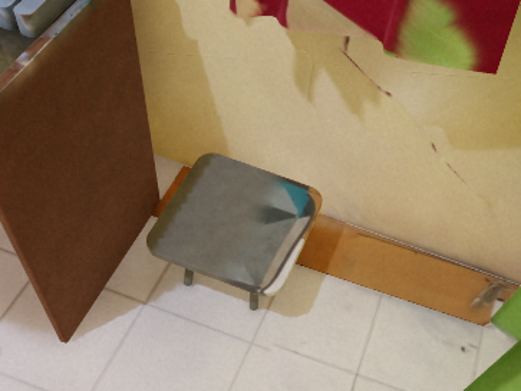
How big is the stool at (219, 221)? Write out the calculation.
Actual size ≈ 38.0 cm
Opposite edges: (170, 199), (297, 258)
Size in pixels = √((297 - 170)² + (258 - 199)²) = 140 px
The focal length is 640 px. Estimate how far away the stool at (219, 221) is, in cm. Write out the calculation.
Depth = focal length × actual size / size in pixels = 640 × 38.0 / 140 = 173.7 cm
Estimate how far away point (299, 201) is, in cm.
177.7
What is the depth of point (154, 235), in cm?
165.0
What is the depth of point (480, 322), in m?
1.86
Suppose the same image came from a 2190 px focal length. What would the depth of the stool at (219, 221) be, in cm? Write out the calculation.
Depth = focal length × actual size / size in pixels = 2190 × 38.0 / 140 = 594.4 cm
